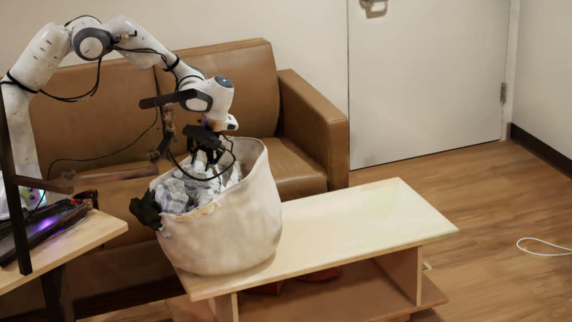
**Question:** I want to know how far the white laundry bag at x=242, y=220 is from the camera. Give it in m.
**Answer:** 3.07 m.

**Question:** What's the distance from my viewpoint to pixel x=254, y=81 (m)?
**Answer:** 4.22 m.

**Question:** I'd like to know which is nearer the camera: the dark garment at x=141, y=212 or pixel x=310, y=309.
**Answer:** The dark garment at x=141, y=212.

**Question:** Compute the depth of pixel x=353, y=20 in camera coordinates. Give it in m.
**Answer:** 4.51 m.

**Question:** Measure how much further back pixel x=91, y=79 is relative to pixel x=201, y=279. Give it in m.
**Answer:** 0.84 m.

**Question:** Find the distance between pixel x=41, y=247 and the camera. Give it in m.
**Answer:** 2.76 m.

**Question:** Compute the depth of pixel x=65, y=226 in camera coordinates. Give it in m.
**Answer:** 2.84 m.

